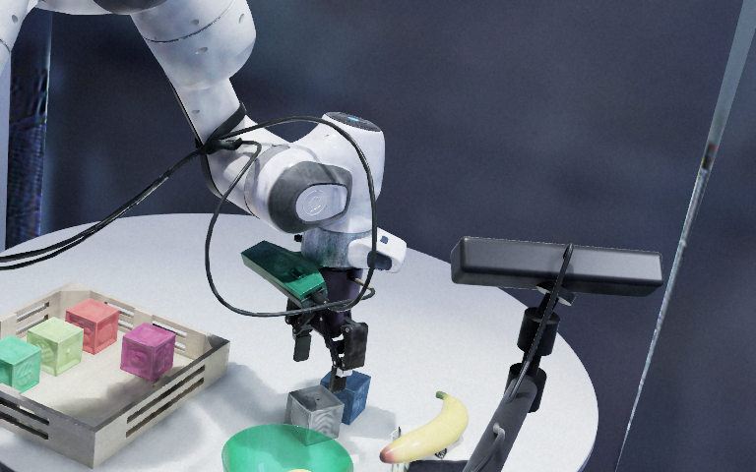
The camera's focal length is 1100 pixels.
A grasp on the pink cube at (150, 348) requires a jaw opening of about 0.08 meters.
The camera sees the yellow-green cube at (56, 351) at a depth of 1.48 meters.
